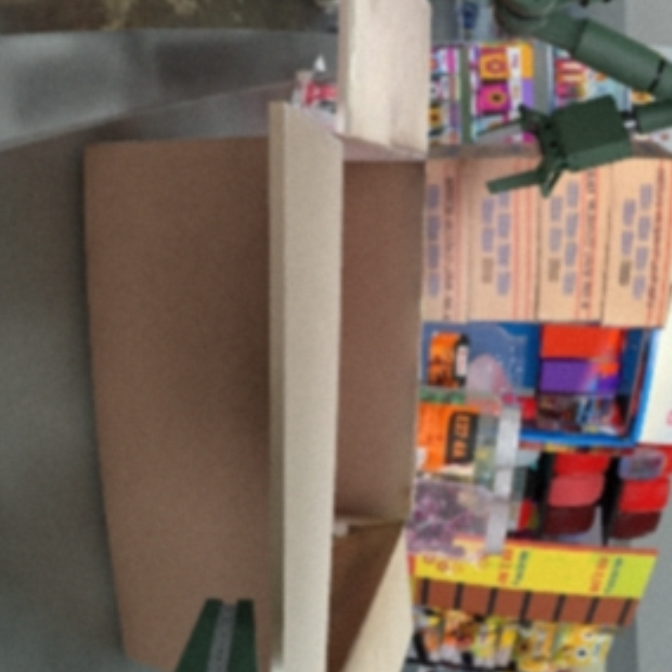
- Which is nearest the camera out of the spot at [391, 330] and the open brown cardboard box @ [249, 349]?
- The open brown cardboard box @ [249, 349]
- Please report the distance between the lens and the spot at [311, 48].
- Roughly 19.6 inches
- Of the spot at [162, 623] and the spot at [221, 389], which lies nearer to the camera?
- The spot at [221, 389]
